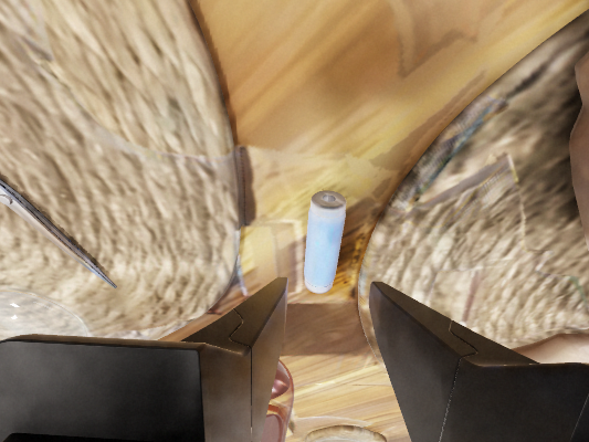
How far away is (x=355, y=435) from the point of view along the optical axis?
0.289 metres

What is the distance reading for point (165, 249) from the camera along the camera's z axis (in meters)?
0.148

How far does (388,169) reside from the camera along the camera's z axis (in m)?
0.122

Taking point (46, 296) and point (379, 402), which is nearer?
point (46, 296)

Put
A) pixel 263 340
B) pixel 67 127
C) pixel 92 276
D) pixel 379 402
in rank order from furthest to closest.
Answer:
pixel 379 402, pixel 92 276, pixel 67 127, pixel 263 340

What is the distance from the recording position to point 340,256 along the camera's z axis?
15.3 centimetres

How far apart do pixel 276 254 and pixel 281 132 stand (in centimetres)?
6.9

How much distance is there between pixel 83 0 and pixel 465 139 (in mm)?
141

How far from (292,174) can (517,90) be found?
0.288ft

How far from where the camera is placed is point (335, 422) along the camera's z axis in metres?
0.287

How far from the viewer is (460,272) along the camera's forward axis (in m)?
0.147

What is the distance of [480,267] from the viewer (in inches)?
5.70

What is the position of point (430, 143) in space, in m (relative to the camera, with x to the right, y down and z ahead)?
(0.057, -0.033, 0.114)

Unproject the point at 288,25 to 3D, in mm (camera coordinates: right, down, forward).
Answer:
(-2, -66, 93)

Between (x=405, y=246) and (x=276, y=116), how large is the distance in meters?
0.089

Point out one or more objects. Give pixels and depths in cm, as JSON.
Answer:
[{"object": "light blue thread spool", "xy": [324, 222], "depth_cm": 11.9}, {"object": "long silver scissors", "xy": [16, 200], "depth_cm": 12.9}]

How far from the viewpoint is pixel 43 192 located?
131mm

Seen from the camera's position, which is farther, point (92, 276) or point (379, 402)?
point (379, 402)
